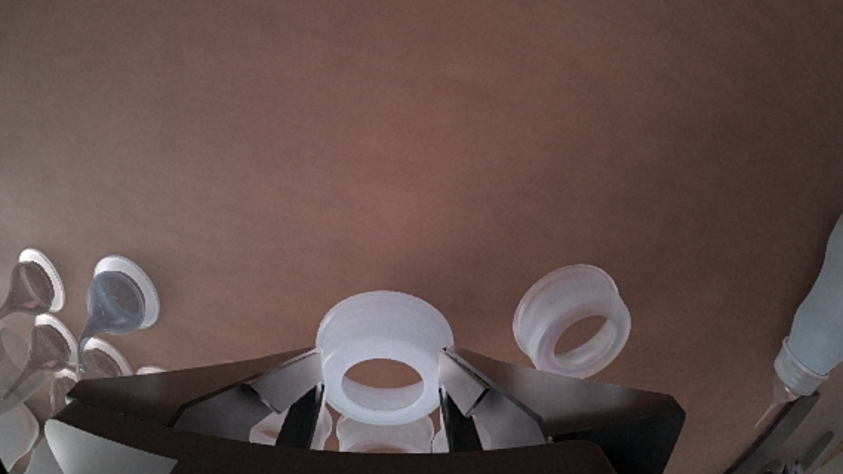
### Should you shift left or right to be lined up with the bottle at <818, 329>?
right

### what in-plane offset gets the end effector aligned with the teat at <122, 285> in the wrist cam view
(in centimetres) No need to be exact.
left 10 and up 2

